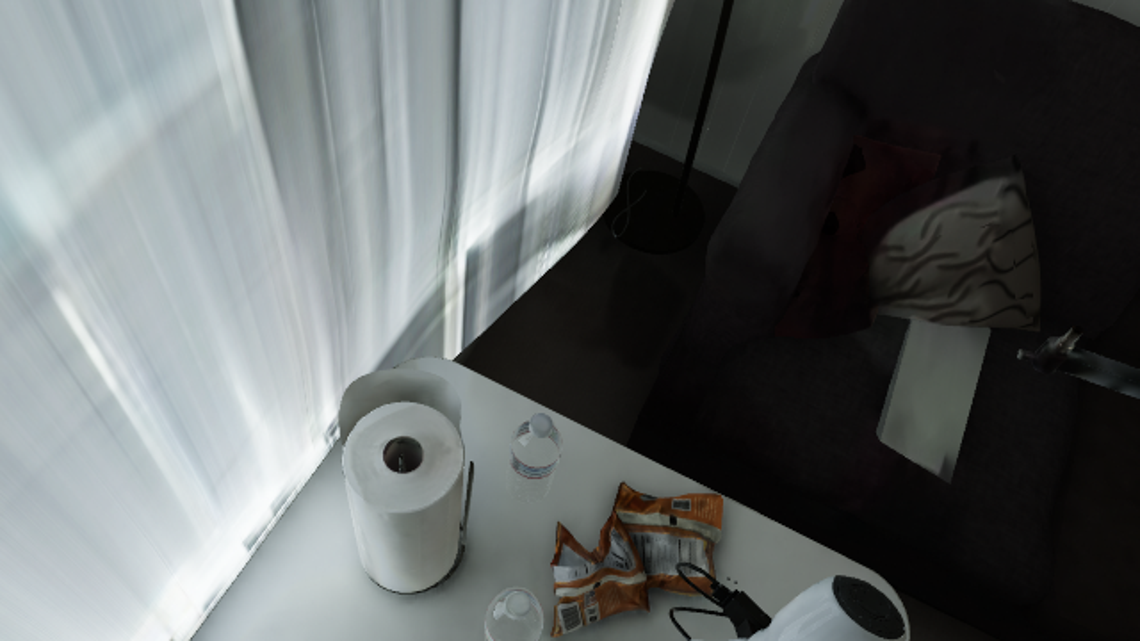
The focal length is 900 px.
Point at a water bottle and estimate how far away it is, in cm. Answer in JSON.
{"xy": [526, 460], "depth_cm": 108.8}
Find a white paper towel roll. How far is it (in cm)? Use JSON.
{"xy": [399, 556], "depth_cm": 100.2}
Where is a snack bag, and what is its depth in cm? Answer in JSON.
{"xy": [622, 574], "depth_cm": 111.7}
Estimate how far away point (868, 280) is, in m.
1.792
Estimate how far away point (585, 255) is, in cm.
239.4
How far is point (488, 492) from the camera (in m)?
1.215
